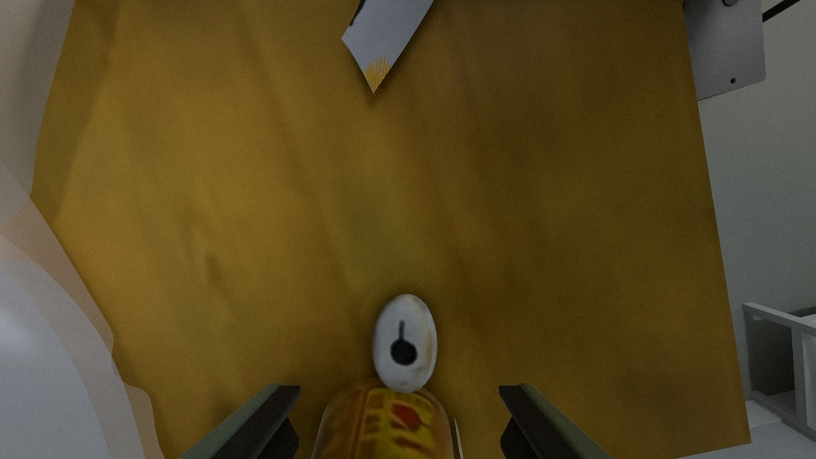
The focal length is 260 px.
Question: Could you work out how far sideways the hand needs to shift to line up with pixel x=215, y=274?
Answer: left by 0.107 m

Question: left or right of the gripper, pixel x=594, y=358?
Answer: right

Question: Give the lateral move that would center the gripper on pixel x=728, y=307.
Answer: right by 0.192 m

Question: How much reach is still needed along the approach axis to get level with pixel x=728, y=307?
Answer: 0.044 m

